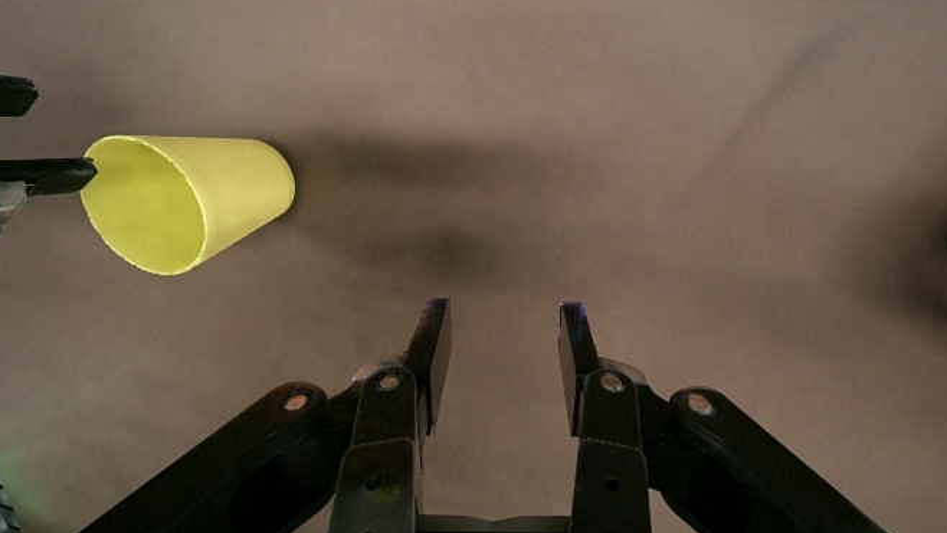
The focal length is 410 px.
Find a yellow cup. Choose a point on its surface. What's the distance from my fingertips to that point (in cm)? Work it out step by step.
Where the fingertips would meet: at (509, 329), depth ≈ 14.1 cm
Yellow cup: at (241, 190), depth ≈ 23.5 cm
Forward = object depth - fingertip depth = 23.5 - 14.1 = 9.4 cm
Right of the fingertips ≈ -15.7 cm
Down from the fingertips ≈ -5.8 cm
Distance = √(forward² + right² + down²) = √(9.4² + (-15.7)² + (-5.8)²) = 19.2 cm
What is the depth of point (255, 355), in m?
0.354
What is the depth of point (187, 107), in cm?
28.6
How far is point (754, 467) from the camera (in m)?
0.074
